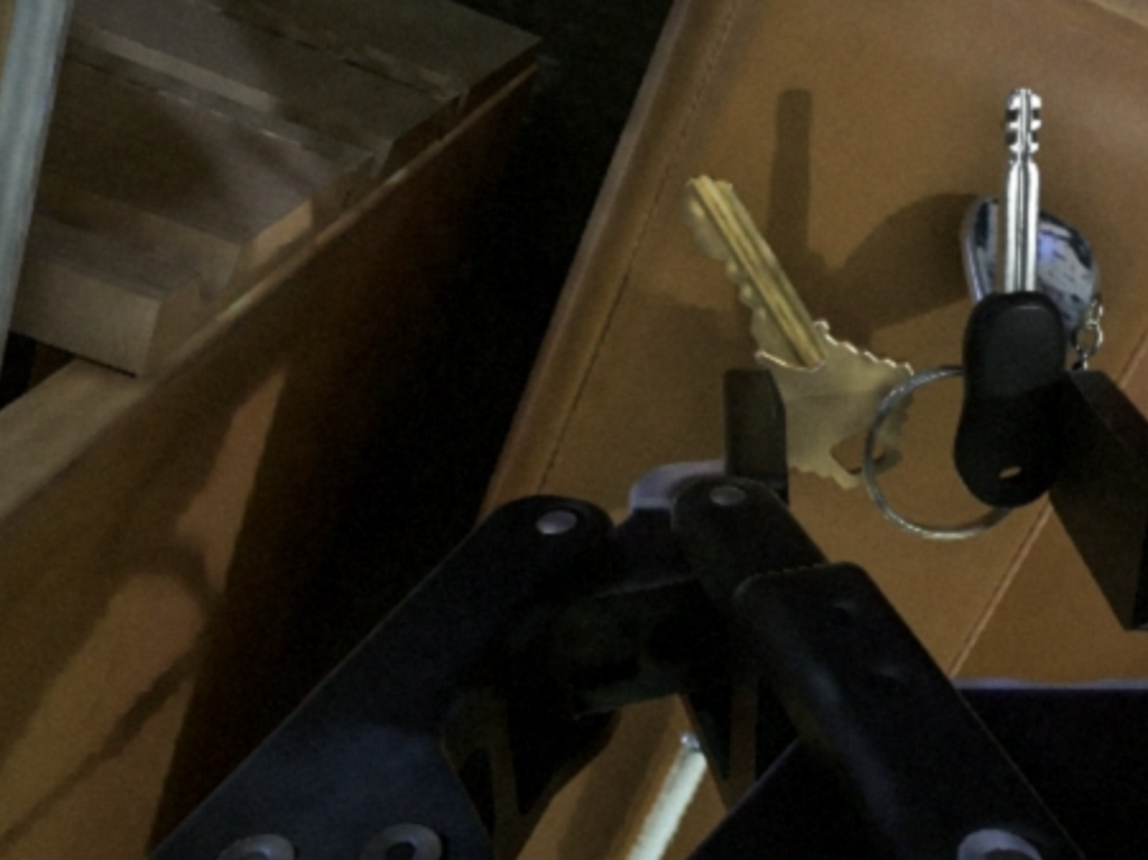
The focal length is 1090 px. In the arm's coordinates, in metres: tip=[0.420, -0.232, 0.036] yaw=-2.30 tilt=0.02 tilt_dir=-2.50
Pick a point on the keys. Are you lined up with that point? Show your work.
Keys: at (1054, 287)
Spot straight below the gripper: (871, 329)
Error right in the image ~ 0.026 m
Error up in the image ~ 0.016 m
Image right, in the arm's axes = (cos(yaw), sin(yaw)) = (cos(-2.30), sin(-2.30)) = (-0.666, -0.746)
Image up, in the arm's axes = (-sin(yaw), cos(yaw)) = (0.746, -0.666)
Move = error right * image right + error up * image up = 0.026 * (-0.666, -0.746) + 0.016 * (0.746, -0.666) = (-0.005, -0.030) m
Goal = tip + move = (0.420, -0.232) + (-0.005, -0.030) = (0.415, -0.262) m
Distance to move = sqrt((-0.005)**2 + (-0.030)**2) = 0.030 m
Lined up (within 0.02 m)? 0.030 >= 0.02, so no
